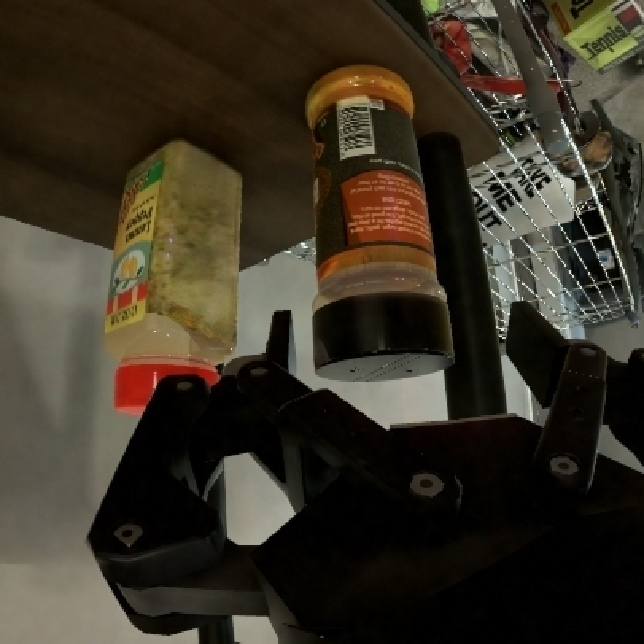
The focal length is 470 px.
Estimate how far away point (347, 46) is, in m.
0.19
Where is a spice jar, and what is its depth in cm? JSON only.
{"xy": [387, 204], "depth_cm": 17.7}
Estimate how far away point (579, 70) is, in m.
1.43
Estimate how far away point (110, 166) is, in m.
0.26
